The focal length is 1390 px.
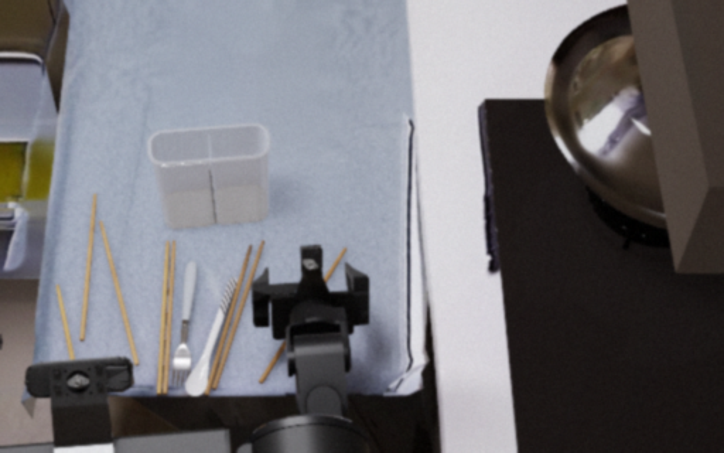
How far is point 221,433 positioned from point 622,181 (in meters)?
0.692

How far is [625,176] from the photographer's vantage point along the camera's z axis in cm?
172.3

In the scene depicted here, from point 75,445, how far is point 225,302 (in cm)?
63.1

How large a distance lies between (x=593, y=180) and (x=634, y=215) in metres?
0.070

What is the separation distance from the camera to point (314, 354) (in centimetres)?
162.8

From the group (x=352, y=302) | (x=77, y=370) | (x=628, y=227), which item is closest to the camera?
(x=77, y=370)

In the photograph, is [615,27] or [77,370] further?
[615,27]

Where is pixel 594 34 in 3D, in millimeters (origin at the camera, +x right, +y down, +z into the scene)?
(313, -258, 1877)

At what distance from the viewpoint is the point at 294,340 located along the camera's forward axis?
1.639 metres

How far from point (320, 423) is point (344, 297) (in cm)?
44.7

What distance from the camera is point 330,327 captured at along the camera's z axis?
65.81 inches

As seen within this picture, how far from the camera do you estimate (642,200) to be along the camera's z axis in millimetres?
1725

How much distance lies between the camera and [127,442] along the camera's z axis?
125.5 centimetres

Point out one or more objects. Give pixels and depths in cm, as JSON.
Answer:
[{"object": "fork", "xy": [181, 360], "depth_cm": 182.4}, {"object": "clear plastic utensil holder", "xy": [229, 191], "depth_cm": 188.7}, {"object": "white long spoon", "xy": [193, 385], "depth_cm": 180.1}]

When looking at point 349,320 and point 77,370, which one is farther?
point 349,320

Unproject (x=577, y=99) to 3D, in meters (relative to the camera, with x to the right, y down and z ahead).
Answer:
(0.277, -0.162, 1.788)

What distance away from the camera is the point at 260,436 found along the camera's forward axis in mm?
1283

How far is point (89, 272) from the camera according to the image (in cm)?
189.5
